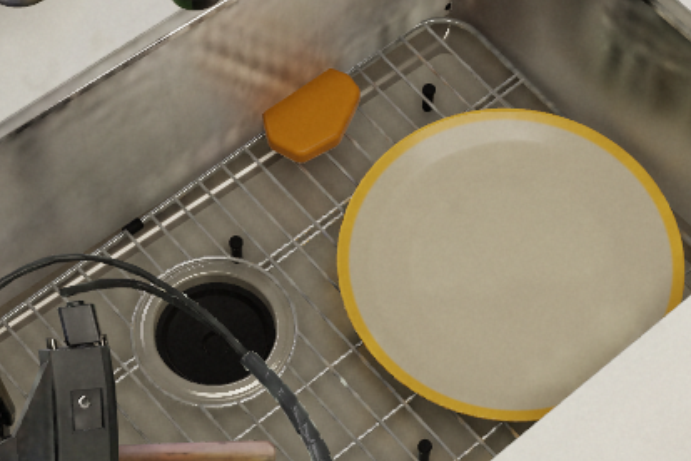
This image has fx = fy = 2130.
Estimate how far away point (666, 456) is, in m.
1.39
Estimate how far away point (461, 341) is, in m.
1.65
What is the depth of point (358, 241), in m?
1.67
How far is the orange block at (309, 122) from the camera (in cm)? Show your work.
Real size ≈ 8.7 cm
Edge pixels: (270, 148), (359, 90)
Apparent size = √((359 - 270)² + (148 - 90)²) = 106 px
Depth = focal length × real size / apparent size = 2130 × 8.7 / 106 = 174.8 cm
